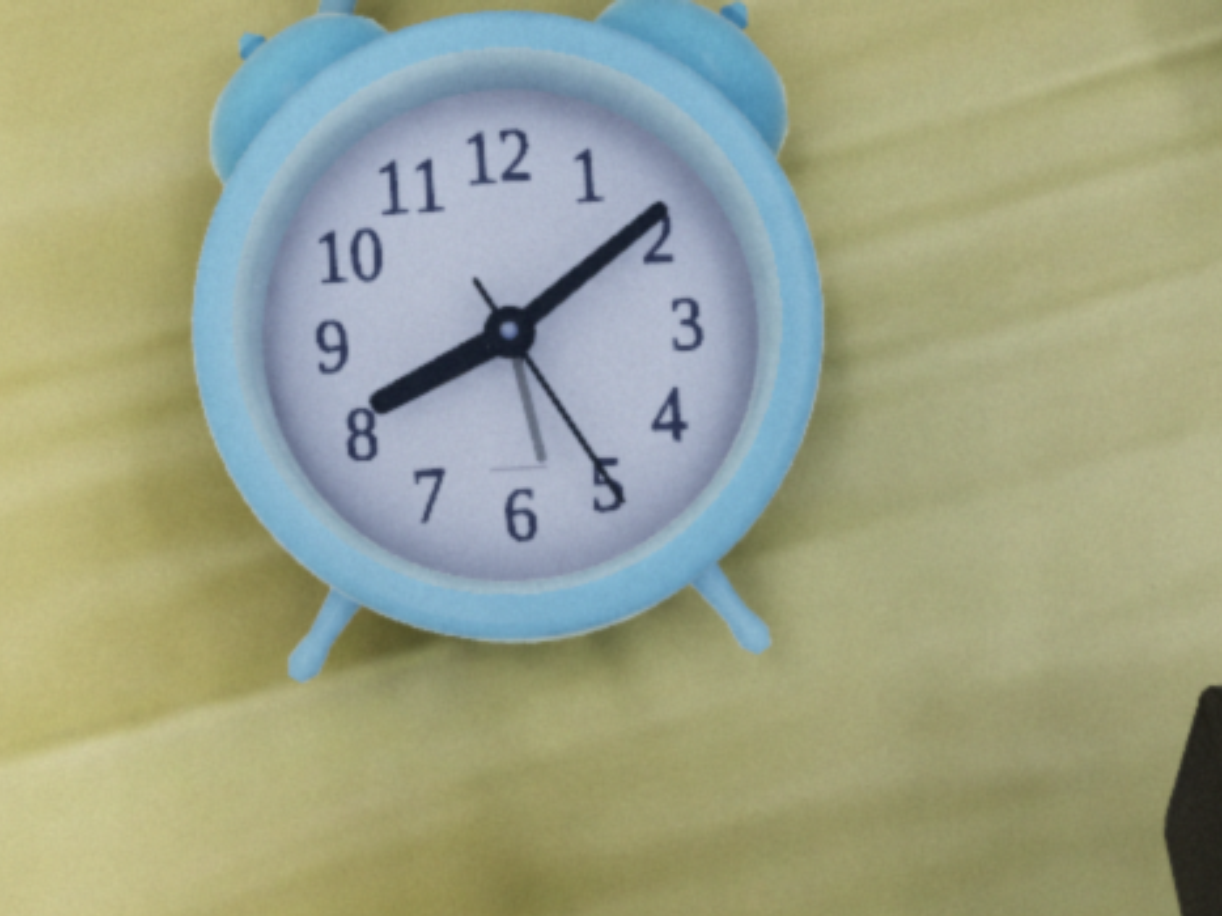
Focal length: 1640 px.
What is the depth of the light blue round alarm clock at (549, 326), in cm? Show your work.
True size ≈ 8.5 cm
Opposite edges: (193, 349), (823, 309)
Apparent size = sqrt((823 - 193)^2 + (349 - 309)^2) = 631 px
Distance = focal length * true size / apparent size = 1640 * 8.5 / 631 = 22.1 cm
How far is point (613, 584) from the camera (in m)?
0.22
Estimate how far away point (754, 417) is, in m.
0.22
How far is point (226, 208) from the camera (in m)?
0.22
